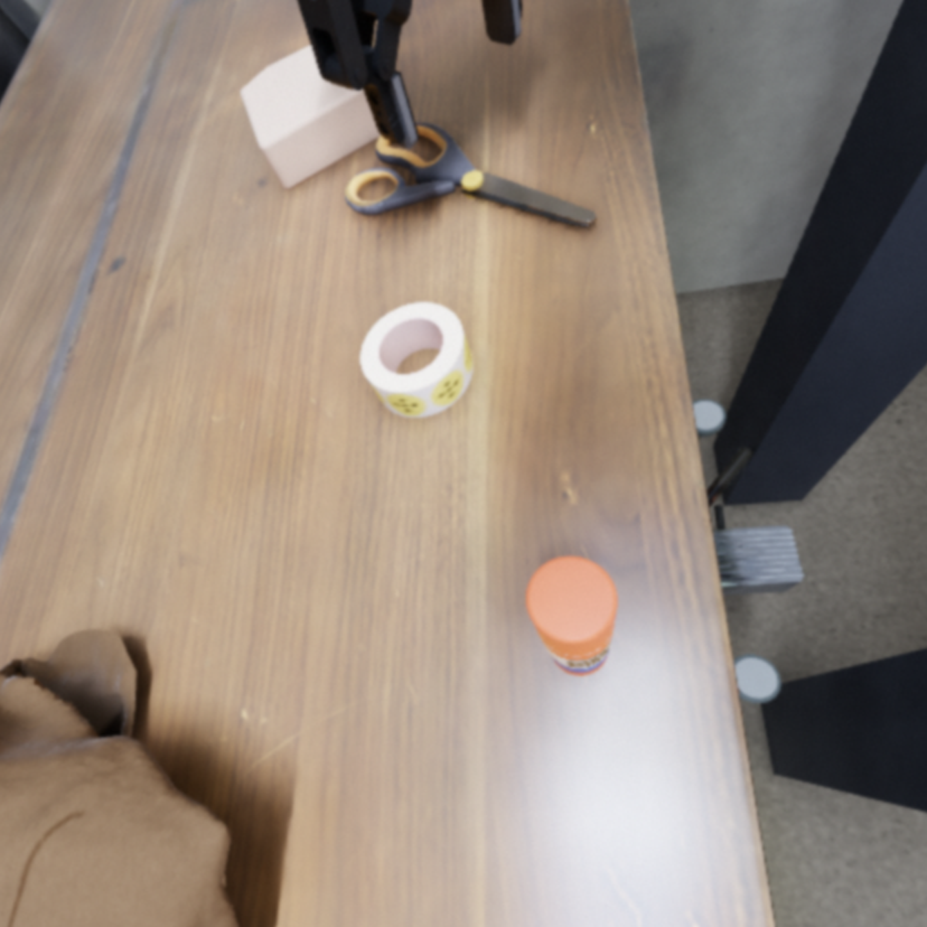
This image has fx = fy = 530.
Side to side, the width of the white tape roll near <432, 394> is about 61mm.
